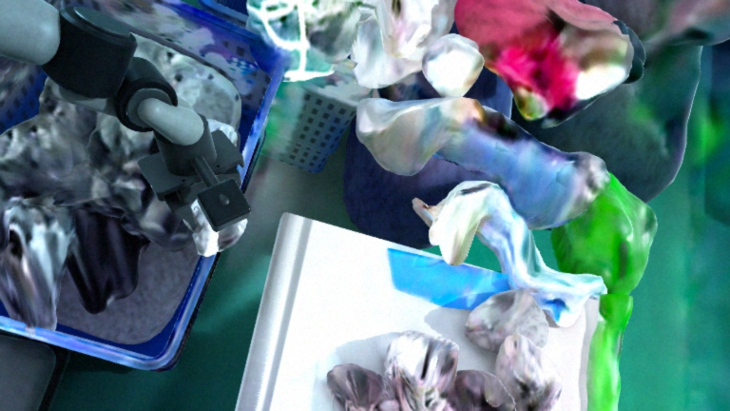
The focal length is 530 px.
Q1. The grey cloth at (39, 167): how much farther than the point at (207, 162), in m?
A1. 0.228 meters.

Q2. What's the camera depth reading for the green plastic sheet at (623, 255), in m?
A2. 0.877 meters.

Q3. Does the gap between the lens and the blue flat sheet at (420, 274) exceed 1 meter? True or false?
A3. False.

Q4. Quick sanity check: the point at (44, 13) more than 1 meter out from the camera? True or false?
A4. False.

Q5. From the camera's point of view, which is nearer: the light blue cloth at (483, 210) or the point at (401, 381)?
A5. The point at (401, 381).

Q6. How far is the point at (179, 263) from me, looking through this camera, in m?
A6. 1.038 meters.

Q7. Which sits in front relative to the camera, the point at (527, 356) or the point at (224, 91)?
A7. The point at (527, 356).

